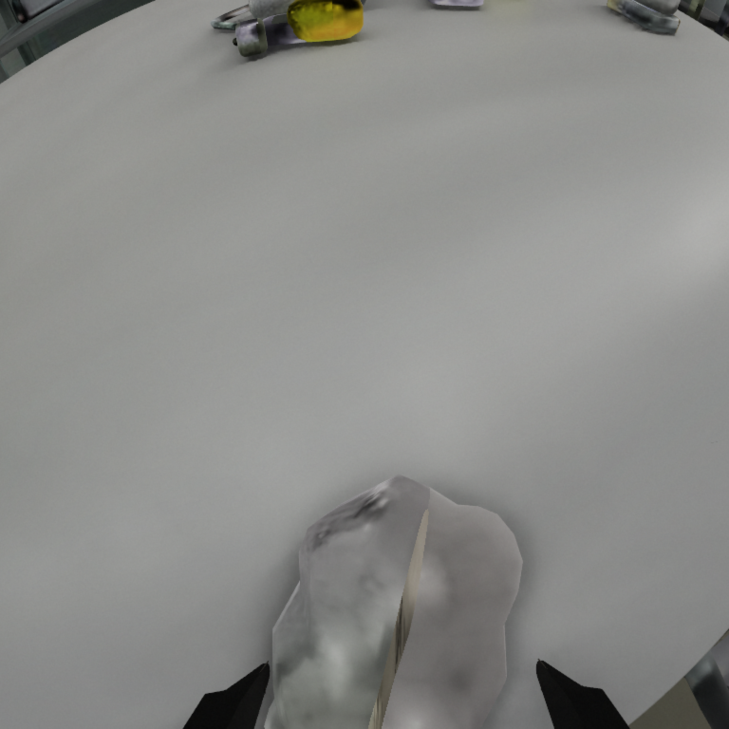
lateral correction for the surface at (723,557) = Right.
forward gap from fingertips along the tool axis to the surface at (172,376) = 6cm.
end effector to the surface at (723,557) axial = 2cm.
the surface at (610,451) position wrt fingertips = Right: 11cm, then up: 8cm, then forward: 5cm.
